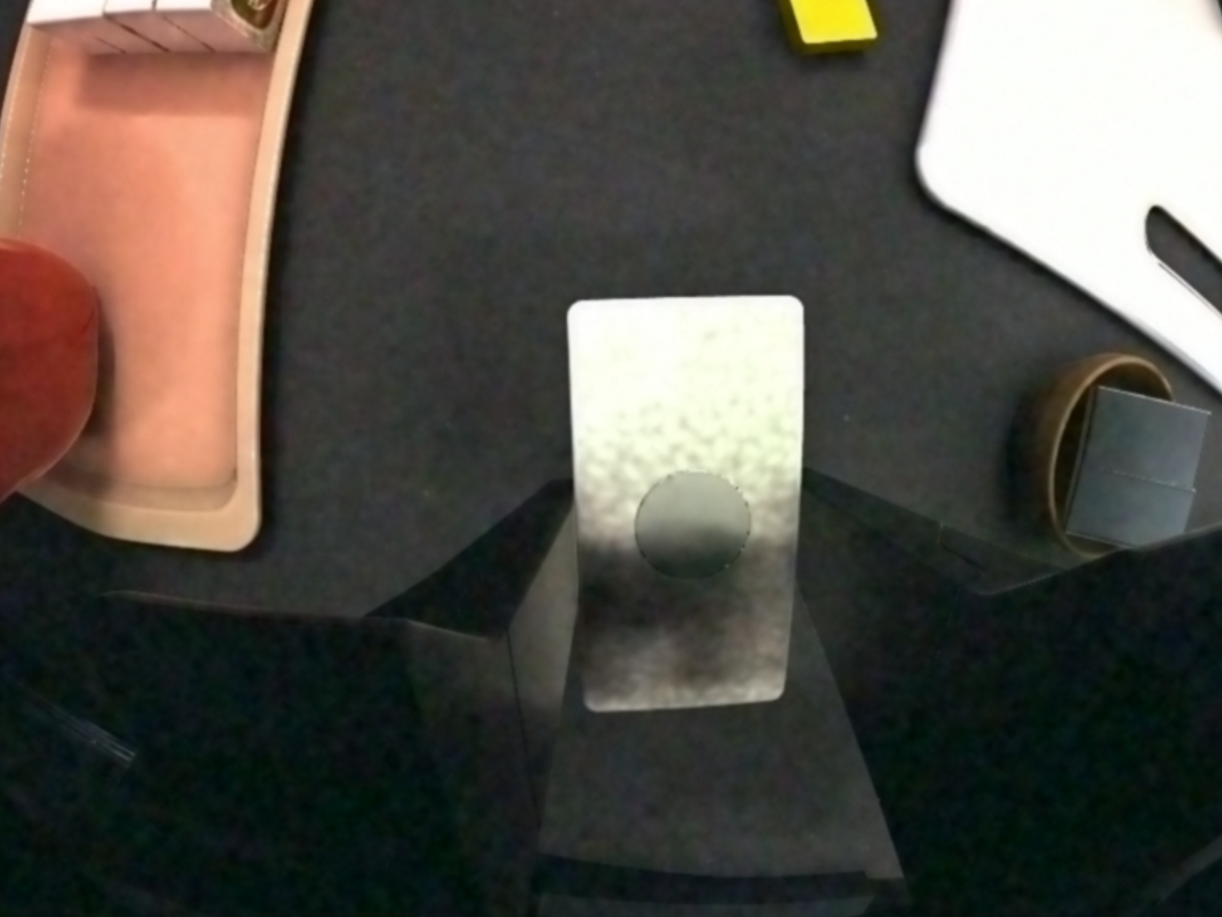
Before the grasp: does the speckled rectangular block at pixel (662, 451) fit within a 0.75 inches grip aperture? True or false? False
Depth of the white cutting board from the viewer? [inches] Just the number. 6.0
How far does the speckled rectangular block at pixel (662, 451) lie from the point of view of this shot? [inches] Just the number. 3.7
